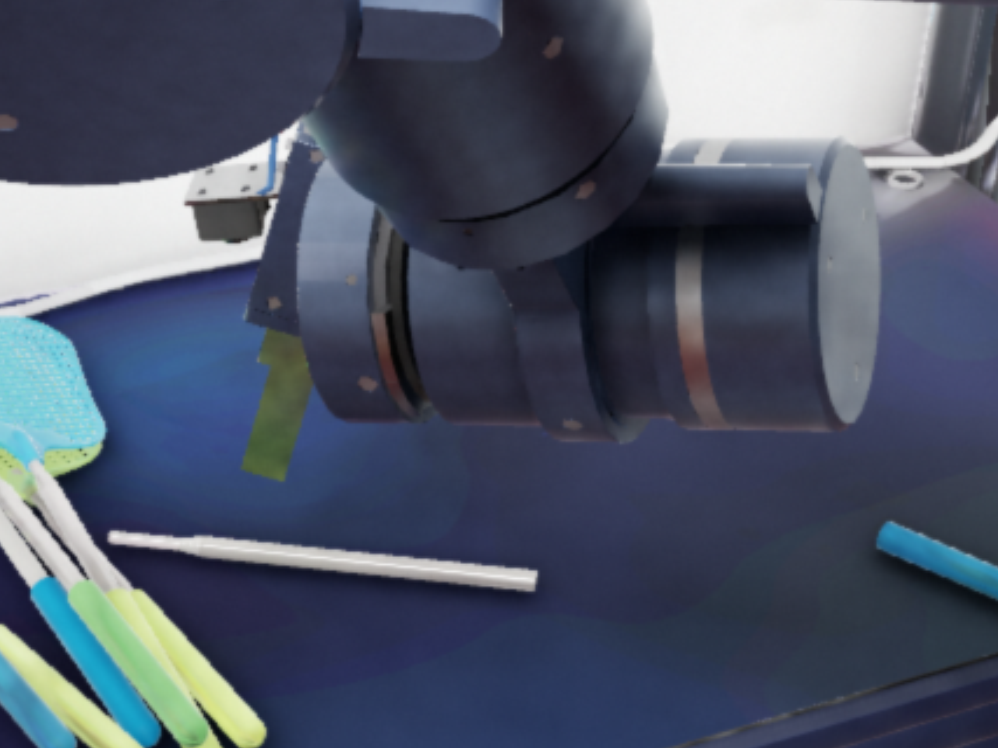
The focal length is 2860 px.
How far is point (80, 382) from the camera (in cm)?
119.6
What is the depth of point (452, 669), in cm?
107.2
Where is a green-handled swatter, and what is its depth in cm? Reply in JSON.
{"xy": [17, 510], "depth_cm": 108.9}
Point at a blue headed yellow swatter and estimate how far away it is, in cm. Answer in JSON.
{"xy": [85, 550], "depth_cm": 107.9}
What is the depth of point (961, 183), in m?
1.459
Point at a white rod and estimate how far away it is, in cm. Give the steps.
Pixel: (272, 552)
Opposite edges: (109, 537), (534, 581)
Size in the image = √((534 - 109)² + (581 - 537)²) = 427 px
Real size ≈ 16.6 cm
Depth = focal length × real size / size in the image = 2860 × 16.6 / 427 = 111.2 cm
